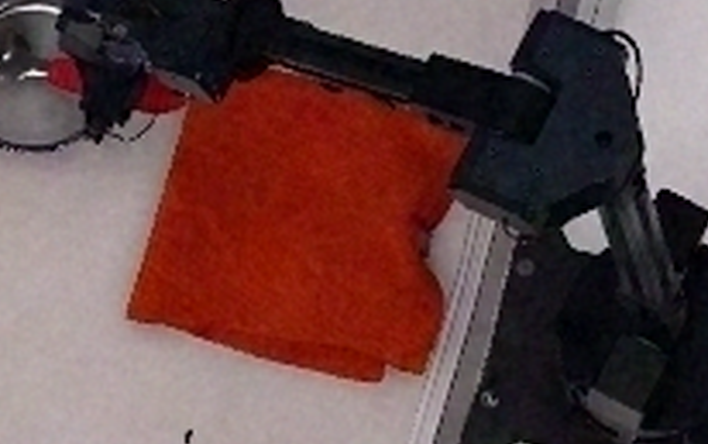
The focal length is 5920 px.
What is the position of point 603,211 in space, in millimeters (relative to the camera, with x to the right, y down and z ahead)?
(122, -5, 2912)

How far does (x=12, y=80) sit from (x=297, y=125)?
0.516 feet

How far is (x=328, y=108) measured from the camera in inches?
127.07

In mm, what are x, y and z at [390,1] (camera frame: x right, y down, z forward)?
(20, -121, 3255)

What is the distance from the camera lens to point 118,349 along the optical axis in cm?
320.0

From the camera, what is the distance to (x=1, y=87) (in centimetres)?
323.1

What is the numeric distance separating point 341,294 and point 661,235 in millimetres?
282

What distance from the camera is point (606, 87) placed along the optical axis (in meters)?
2.842

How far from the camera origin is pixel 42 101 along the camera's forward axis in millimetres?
3230

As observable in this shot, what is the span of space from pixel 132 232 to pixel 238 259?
61 millimetres

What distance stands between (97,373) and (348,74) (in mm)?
351

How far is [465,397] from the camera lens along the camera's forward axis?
12.981 feet

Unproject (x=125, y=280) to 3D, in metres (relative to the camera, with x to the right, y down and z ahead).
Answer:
(-0.124, 0.032, 3.209)

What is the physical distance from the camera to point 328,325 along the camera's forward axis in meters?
3.196

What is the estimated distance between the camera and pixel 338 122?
3.227m

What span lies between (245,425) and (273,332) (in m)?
0.052

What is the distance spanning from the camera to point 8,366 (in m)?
3.195
